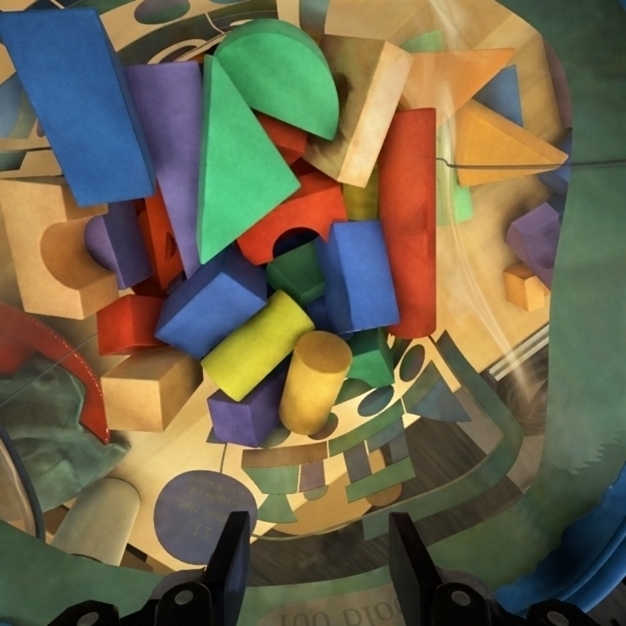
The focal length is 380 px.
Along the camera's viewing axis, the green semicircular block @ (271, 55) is 0.20 meters out.
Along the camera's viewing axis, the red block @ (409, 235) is 0.25 meters out.
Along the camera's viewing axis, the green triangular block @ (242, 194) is 0.21 meters out.
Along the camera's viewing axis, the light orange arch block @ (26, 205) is 0.20 meters out.
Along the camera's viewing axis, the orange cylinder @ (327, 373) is 0.23 meters out.
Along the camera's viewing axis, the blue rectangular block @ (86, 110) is 0.16 meters out.
